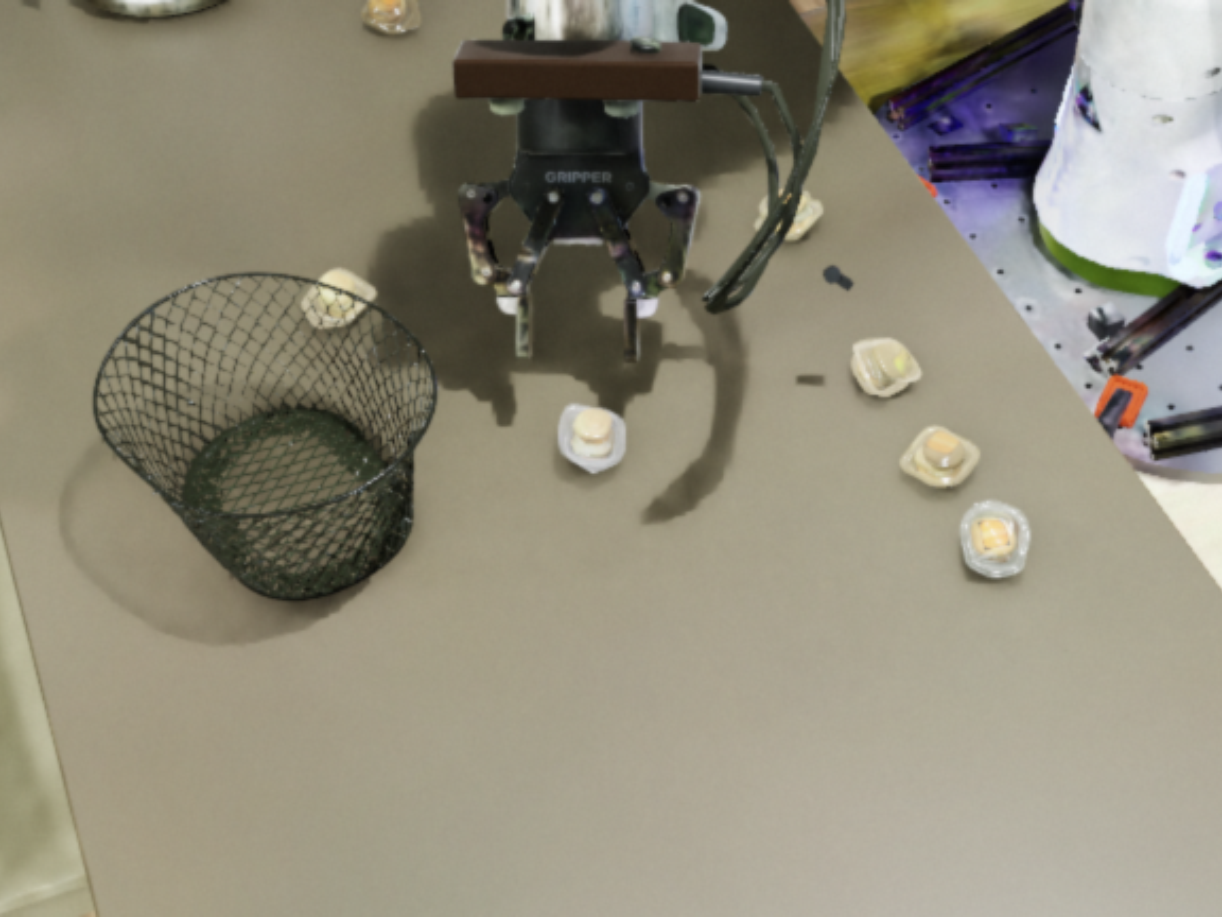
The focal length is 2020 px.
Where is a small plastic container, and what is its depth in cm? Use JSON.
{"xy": [586, 442], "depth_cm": 120.8}
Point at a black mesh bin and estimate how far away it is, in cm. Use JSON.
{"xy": [334, 425], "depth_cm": 125.9}
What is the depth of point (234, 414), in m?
1.273
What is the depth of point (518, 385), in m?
1.276
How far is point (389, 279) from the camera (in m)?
1.342
